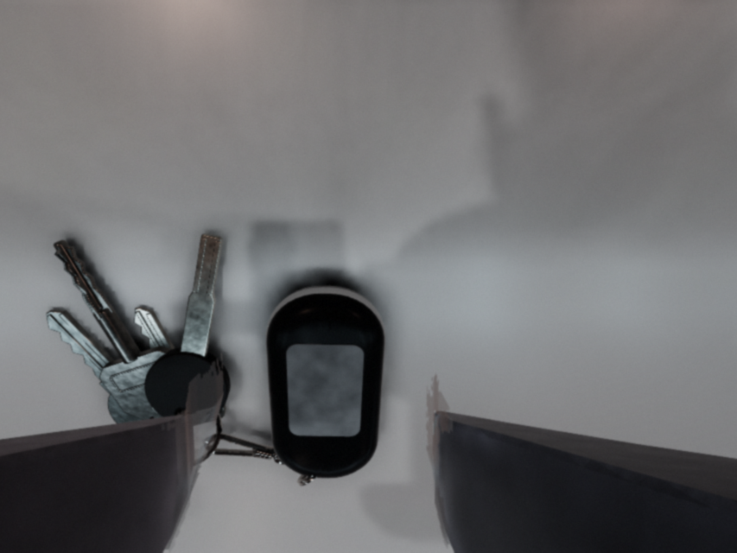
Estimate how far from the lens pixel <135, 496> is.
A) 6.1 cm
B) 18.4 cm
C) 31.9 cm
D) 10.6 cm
A

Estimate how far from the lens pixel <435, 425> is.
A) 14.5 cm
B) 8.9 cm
B

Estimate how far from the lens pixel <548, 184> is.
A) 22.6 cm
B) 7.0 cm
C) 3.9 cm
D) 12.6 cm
D

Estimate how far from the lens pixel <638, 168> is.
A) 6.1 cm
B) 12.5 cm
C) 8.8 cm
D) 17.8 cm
B

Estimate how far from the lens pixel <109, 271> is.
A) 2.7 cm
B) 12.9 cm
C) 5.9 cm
B

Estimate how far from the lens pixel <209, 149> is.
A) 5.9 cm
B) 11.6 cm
B

